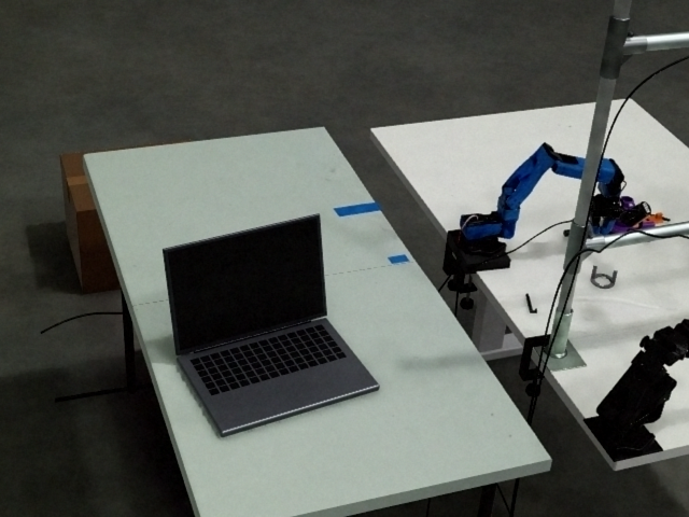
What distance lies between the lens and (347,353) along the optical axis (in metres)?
2.147

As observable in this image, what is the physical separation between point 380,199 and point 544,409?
3.747ft

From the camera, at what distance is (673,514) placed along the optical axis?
288.9 cm

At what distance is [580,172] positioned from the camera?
2.362 meters

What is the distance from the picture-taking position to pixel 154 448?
2.970m

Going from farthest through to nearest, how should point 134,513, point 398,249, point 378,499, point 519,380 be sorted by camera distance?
1. point 519,380
2. point 134,513
3. point 398,249
4. point 378,499

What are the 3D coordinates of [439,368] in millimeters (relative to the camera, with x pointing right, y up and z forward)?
(178, -206, 2150)

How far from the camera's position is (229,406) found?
2009 mm

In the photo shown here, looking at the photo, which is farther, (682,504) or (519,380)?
(519,380)

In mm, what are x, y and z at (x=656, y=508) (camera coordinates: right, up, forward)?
(787, -632, 2901)

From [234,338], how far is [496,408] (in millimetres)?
502

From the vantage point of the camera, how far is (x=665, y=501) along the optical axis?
2.924 m

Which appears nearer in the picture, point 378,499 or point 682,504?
point 378,499

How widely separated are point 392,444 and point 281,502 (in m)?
0.234

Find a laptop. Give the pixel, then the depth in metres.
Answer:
(214, 283), 2.094 metres

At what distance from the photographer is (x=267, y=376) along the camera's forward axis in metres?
2.080

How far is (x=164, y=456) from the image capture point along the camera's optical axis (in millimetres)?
2950

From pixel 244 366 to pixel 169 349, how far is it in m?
0.157
